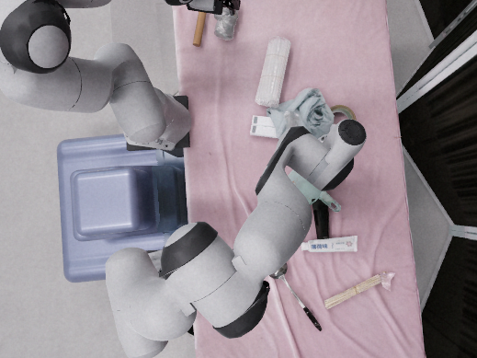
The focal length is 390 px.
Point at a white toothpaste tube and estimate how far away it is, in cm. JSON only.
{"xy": [349, 242], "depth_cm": 125.3}
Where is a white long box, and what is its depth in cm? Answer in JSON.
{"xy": [266, 128], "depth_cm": 126.9}
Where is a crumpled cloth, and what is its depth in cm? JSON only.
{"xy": [314, 118], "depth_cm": 123.0}
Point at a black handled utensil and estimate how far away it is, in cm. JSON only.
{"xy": [276, 275], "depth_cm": 121.3}
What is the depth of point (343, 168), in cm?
90.7
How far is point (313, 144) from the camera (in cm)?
90.8
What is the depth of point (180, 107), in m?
1.230
